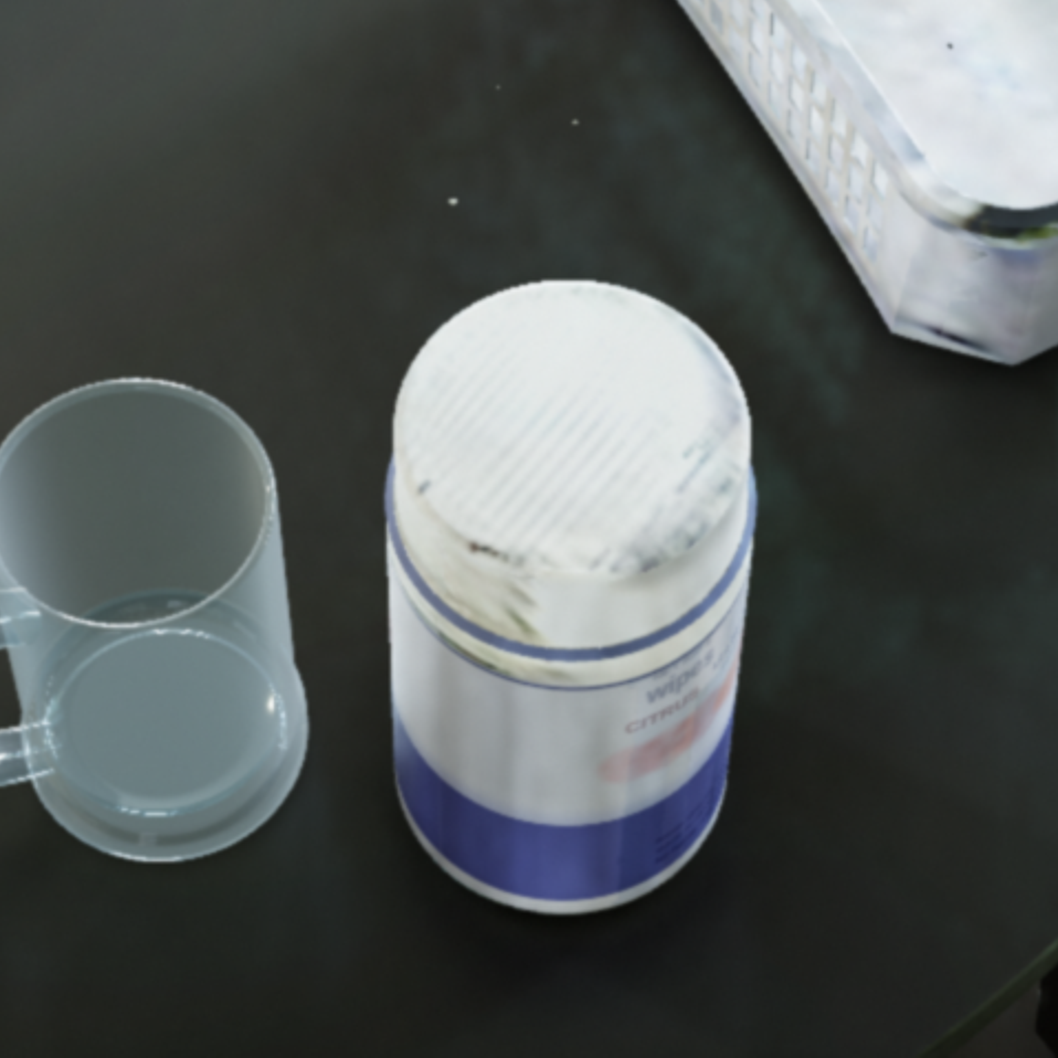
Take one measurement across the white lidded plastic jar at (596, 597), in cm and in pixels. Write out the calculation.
Real size ≈ 10.6 cm
Opposite edges: (388, 597), (746, 597)
Size in pixels = 746 - 388 = 358 px
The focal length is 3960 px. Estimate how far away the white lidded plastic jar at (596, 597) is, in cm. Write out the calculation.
Depth = focal length × real size / size in pixels = 3960 × 10.6 / 358 = 117.3 cm
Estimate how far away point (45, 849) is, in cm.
129.1
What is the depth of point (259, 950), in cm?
127.0
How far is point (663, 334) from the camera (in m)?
1.146
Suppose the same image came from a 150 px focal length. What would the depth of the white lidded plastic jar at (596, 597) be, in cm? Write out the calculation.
Depth = focal length × real size / size in pixels = 150 × 10.6 / 358 = 4.4 cm
